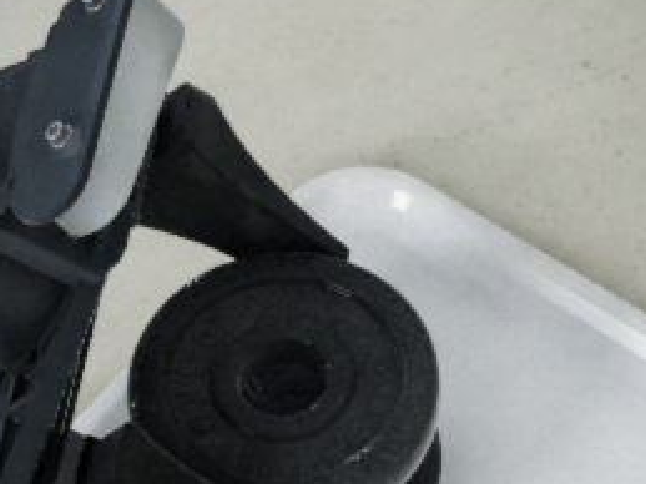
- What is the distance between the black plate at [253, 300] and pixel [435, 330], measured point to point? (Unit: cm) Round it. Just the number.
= 9
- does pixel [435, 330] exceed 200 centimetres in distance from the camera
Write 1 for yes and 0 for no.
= 0
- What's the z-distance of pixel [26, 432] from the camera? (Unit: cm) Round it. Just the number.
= 88
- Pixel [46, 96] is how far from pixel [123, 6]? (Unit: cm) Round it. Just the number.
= 3
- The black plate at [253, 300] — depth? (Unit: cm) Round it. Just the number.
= 96
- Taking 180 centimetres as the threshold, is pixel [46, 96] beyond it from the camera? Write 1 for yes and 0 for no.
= 0
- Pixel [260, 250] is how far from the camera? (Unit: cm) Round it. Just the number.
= 98
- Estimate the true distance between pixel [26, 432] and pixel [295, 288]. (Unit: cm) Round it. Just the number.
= 12
